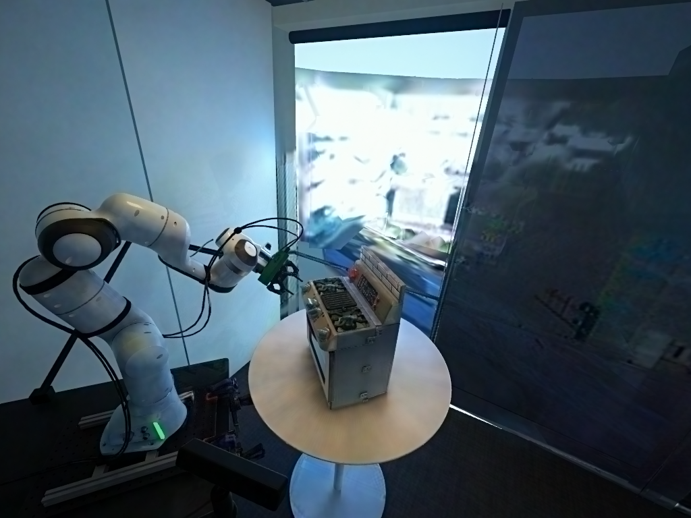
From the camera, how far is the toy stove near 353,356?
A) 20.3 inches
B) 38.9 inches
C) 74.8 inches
B
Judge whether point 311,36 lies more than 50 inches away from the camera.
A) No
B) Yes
B
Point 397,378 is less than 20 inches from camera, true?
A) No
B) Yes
A
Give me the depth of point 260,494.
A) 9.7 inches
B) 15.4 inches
B
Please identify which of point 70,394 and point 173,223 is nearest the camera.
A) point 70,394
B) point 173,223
B
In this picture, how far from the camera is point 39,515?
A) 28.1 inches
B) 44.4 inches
A
